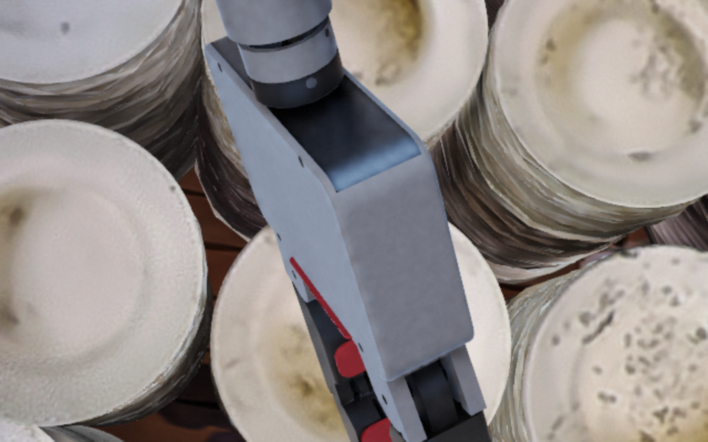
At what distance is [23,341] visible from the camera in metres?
0.93

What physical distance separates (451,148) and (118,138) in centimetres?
36.2

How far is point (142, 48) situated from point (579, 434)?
0.45 metres

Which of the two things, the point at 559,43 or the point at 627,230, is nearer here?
the point at 559,43

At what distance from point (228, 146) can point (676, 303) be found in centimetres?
41.9

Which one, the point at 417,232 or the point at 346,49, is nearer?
the point at 417,232

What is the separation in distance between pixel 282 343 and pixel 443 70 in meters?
0.26

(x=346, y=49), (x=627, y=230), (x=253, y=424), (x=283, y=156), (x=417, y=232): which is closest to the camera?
(x=417, y=232)

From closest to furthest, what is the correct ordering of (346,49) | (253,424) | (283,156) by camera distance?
(283,156) < (253,424) < (346,49)

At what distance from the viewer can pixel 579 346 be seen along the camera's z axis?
0.94 metres

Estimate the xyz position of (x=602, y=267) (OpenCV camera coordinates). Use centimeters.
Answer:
(19.6, 3.7, 94.8)

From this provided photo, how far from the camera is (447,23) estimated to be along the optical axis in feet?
3.29

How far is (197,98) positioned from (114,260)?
314 millimetres

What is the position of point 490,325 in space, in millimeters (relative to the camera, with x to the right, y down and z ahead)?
(108, 83, 952)

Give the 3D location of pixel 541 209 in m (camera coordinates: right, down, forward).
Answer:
(0.162, -0.010, 1.039)

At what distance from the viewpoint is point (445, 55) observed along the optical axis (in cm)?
99.5

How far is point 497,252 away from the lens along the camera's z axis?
126.4cm

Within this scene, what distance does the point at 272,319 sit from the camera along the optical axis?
3.103 feet

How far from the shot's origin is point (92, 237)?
946 mm

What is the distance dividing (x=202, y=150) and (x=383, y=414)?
0.59 m

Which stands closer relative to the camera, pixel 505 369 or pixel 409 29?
pixel 505 369

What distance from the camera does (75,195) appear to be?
37.33 inches

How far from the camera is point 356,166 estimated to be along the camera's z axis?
1.574 ft
